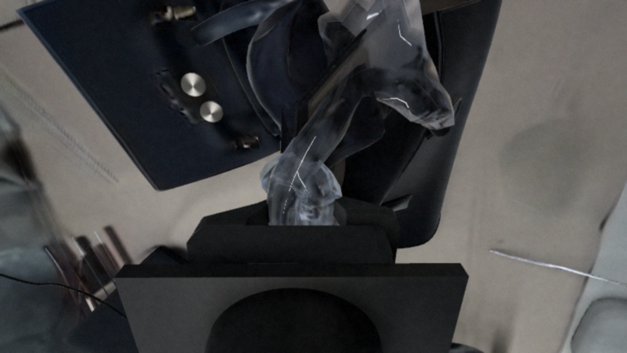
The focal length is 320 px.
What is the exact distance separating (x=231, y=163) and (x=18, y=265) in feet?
2.262

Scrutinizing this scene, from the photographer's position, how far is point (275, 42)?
0.144 metres

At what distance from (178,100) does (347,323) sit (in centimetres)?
33.3

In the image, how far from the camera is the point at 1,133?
0.628 metres

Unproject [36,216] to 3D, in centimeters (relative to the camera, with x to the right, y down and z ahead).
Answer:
(-66.0, 9.6, 75.2)

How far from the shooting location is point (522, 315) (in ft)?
1.356

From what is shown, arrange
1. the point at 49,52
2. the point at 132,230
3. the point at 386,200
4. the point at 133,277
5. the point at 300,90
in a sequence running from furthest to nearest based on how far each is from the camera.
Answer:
the point at 132,230, the point at 49,52, the point at 386,200, the point at 300,90, the point at 133,277

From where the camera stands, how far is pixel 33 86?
1.786 ft

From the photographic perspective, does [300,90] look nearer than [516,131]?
Yes

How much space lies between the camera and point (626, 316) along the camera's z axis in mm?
346

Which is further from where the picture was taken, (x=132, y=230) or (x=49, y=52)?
(x=132, y=230)

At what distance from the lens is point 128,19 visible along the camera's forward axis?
0.973 ft

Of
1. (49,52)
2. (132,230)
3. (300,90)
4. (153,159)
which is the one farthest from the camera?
(132,230)

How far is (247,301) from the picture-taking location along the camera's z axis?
0.300ft

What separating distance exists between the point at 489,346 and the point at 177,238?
531 millimetres

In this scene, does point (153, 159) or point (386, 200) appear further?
point (153, 159)

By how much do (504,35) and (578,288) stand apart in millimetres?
307

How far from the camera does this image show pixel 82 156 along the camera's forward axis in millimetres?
576

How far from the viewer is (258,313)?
8.6 centimetres

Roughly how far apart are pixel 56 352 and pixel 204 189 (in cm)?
72.1

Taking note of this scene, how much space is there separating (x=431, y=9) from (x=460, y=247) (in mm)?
286

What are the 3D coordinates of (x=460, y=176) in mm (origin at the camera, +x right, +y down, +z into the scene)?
(172, 0, 370)

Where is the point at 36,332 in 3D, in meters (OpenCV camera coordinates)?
(-0.674, 0.378, 0.768)
